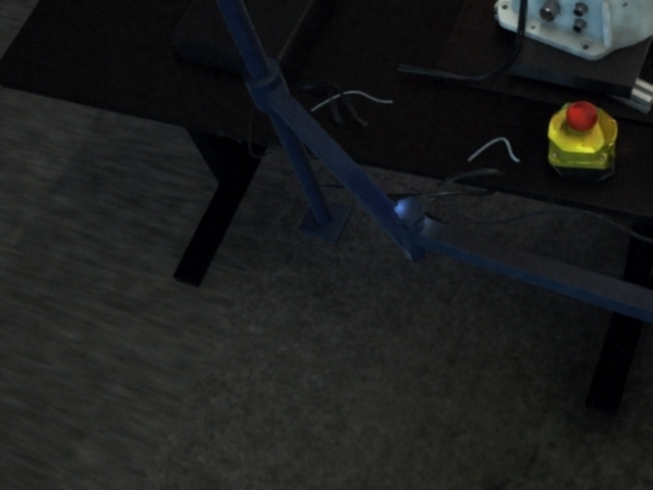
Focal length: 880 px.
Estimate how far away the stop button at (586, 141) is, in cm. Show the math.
Actual size: about 8.1 cm
Endpoints: (549, 139), (615, 143)
Size in the image = sqrt((615 - 549)^2 + (143 - 139)^2) = 66 px
Distance from the camera = focal length * actual size / size in the image = 880 * 8.1 / 66 = 108.0 cm
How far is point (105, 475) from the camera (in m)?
1.936
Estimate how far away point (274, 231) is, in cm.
213.9
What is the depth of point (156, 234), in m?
2.212
